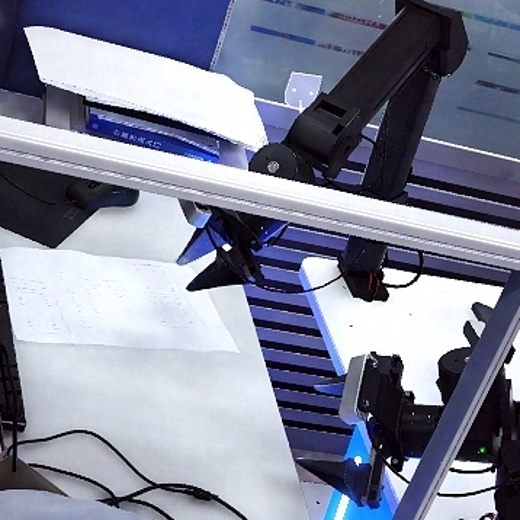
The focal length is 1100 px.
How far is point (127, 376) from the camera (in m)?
1.32
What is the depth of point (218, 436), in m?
1.27
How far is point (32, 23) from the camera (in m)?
1.92
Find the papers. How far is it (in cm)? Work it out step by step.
Pixel: (196, 102)
Edge pixels: (30, 49), (261, 120)
Apparent size = √((261 - 30)² + (120 - 49)²) = 242 px
Real size ≈ 40.0 cm
Depth = focal length × real size / apparent size = 1100 × 40.0 / 242 = 181.8 cm
